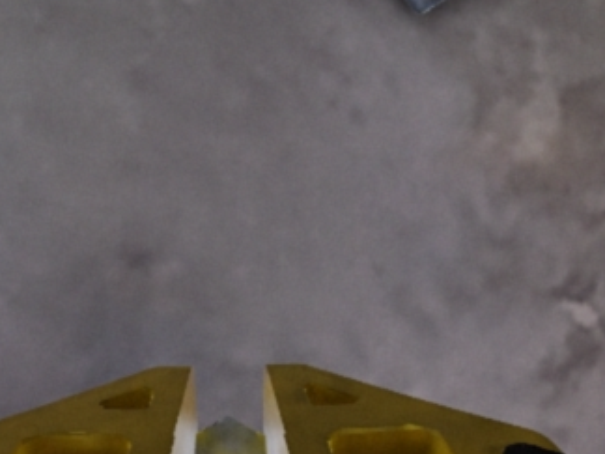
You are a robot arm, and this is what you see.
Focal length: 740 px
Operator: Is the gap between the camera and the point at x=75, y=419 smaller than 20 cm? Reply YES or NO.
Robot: YES
